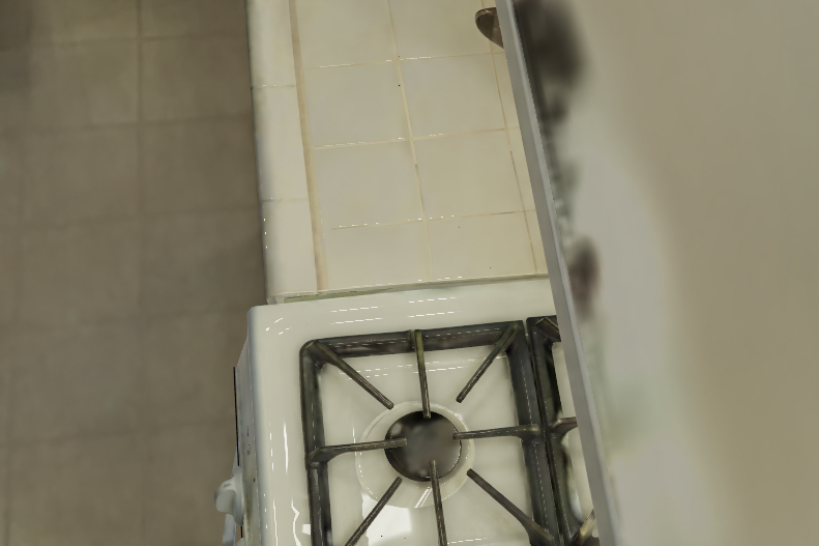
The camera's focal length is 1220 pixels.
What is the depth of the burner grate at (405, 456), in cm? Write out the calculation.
Actual size ≈ 23.2 cm
Edge pixels: (305, 468), (545, 440)
Size in the image = sqrt((545 - 305)^2 + (468 - 440)^2) = 242 px
Distance = focal length * actual size / size in the image = 1220 * 23.2 / 242 = 117.0 cm
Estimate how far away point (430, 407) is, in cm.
121.6
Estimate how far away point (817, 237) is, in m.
0.49
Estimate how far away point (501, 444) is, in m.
1.21
